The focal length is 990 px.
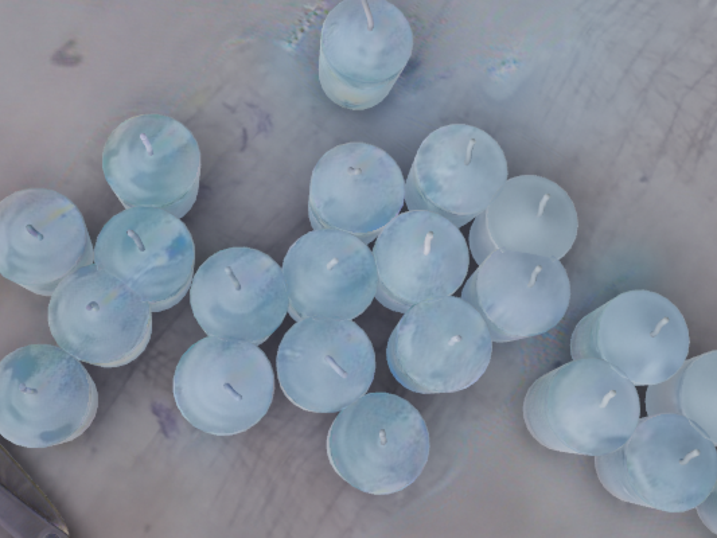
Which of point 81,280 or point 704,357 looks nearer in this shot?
point 81,280

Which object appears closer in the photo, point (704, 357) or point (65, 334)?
point (65, 334)

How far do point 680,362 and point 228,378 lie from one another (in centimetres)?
17.8

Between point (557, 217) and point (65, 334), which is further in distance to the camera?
point (557, 217)

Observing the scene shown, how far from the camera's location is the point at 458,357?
37.8 centimetres

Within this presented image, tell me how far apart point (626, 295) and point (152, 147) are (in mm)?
195

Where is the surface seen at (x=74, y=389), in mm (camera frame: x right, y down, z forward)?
(-104, 44, 361)

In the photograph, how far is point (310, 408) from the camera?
37.2 centimetres

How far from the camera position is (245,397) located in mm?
366

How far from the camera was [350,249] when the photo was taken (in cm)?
38.4

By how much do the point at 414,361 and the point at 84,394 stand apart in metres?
0.125

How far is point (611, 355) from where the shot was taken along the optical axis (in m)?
0.391

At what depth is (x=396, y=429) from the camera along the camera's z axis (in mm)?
370

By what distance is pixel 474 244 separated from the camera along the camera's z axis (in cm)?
42.2

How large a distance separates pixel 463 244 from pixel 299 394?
88 millimetres

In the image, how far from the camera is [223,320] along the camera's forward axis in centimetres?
37.2

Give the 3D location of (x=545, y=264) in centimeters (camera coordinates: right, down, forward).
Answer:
(7.4, -0.2, 39.3)
